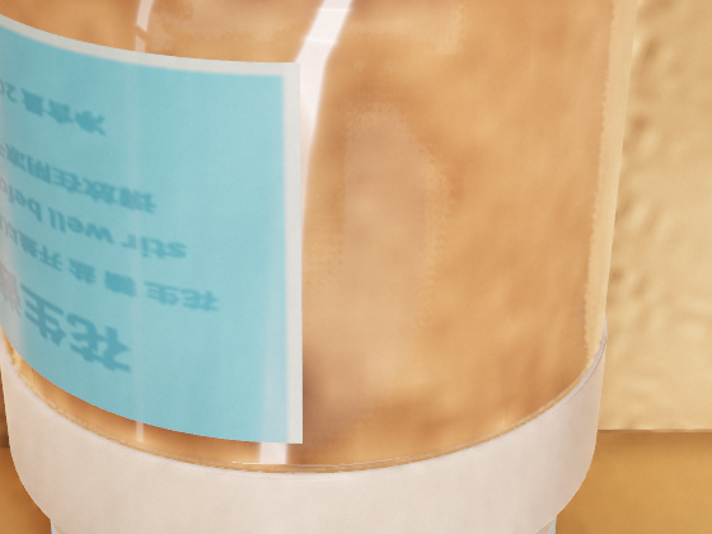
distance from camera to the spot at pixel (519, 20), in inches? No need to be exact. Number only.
5

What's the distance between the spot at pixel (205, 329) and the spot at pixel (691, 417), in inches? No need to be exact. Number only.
4

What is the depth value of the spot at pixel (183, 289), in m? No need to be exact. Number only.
0.14

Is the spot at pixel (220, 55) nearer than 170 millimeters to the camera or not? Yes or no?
Yes

